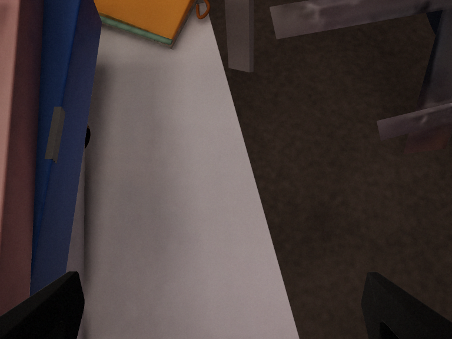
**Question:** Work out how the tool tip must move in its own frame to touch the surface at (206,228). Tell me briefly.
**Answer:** You'd move 1.9 cm left, 14.5 cm down and 23.1 cm forward.

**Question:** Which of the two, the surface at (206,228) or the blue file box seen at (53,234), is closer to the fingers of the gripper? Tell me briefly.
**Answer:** Should be the blue file box seen at (53,234).

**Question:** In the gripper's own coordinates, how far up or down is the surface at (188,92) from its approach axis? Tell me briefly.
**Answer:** Move 4.6 cm down.

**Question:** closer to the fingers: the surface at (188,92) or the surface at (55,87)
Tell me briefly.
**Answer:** Go with the surface at (55,87).

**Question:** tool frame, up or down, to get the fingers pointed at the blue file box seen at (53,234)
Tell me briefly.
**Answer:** It's down.

